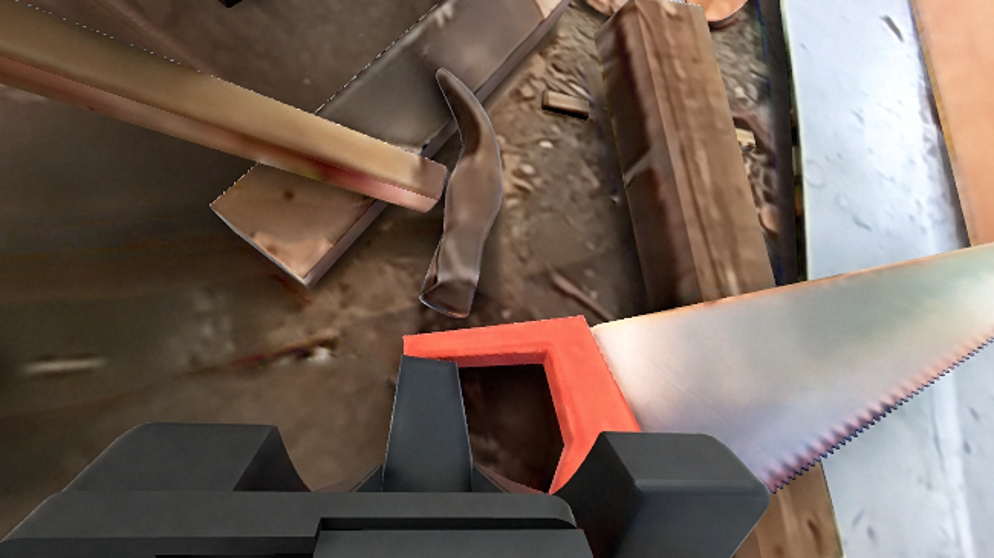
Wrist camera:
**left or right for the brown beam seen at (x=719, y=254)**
right

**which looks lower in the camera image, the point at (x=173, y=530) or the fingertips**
the point at (x=173, y=530)

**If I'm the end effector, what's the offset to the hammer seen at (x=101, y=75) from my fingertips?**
left by 0.110 metres, then up by 0.150 metres, then forward by 0.049 metres

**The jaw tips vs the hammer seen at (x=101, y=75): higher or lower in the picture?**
lower

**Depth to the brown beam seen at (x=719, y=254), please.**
about 0.208 metres

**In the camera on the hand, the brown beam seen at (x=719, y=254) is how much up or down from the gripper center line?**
up by 0.069 metres

